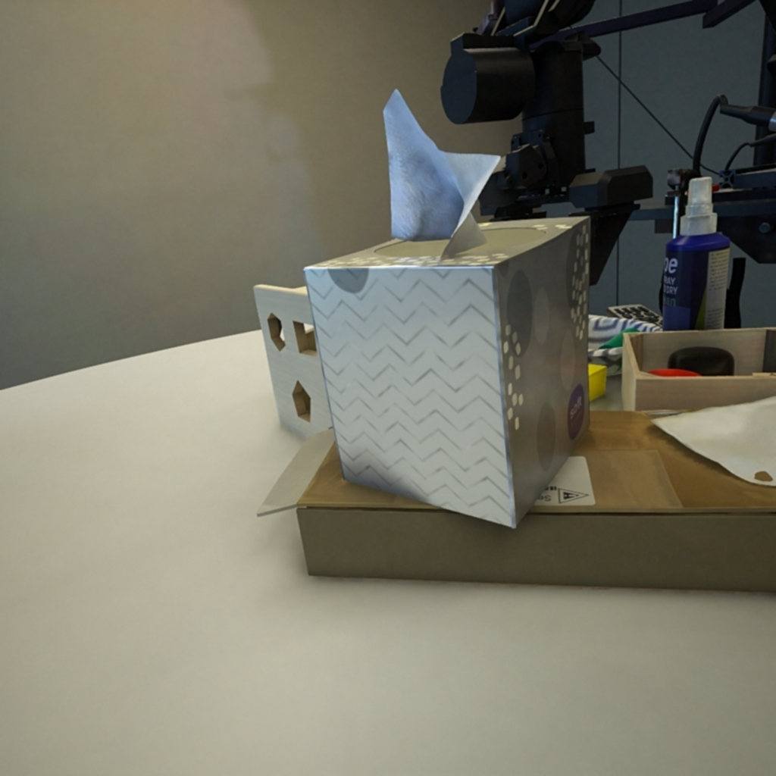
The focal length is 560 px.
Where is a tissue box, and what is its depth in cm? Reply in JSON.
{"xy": [467, 357], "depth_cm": 24.4}
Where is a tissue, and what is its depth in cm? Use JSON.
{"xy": [442, 194], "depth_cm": 29.3}
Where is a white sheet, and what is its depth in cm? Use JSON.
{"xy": [742, 452], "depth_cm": 29.7}
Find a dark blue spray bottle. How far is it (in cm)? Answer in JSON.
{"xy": [690, 274], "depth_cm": 49.5}
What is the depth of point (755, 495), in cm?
26.8
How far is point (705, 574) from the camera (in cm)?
27.5
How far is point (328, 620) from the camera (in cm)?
29.2
